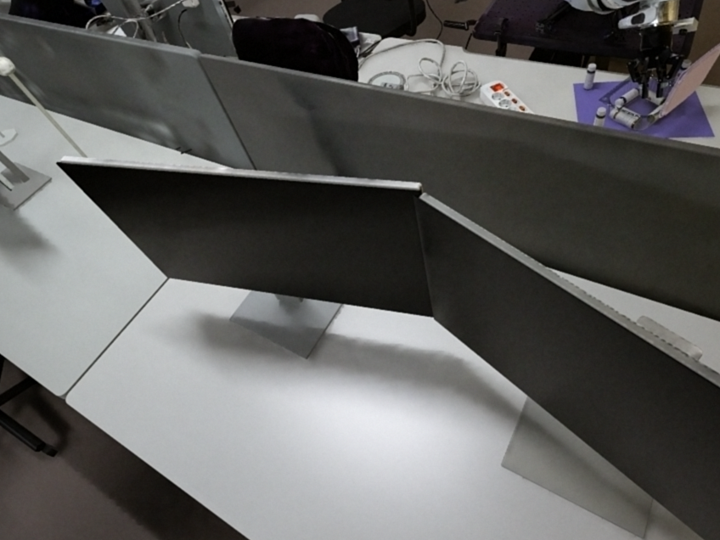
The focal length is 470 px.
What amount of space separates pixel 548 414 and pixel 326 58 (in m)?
0.878

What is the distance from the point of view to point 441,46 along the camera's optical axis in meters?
1.657

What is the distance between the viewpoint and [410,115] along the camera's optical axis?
91.5 centimetres

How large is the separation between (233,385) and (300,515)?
316 millimetres

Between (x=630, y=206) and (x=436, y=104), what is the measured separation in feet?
1.305

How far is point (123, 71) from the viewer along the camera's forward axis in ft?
4.542

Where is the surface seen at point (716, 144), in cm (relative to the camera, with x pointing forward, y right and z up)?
(115.9, 92.9, 32.6)

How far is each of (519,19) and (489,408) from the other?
1379 mm

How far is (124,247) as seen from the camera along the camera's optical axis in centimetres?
139.3

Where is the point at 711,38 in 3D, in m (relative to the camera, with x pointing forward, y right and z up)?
(2.448, 1.956, 1.284)

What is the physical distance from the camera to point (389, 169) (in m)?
1.091

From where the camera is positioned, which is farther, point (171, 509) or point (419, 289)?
point (171, 509)

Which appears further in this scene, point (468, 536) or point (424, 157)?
point (424, 157)

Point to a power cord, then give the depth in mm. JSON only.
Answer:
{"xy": [441, 81], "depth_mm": 1495}

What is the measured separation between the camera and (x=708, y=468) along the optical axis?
0.514 metres

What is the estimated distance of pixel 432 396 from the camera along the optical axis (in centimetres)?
95.6

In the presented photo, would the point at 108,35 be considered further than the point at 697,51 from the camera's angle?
No

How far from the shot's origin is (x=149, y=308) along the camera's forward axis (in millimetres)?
1243
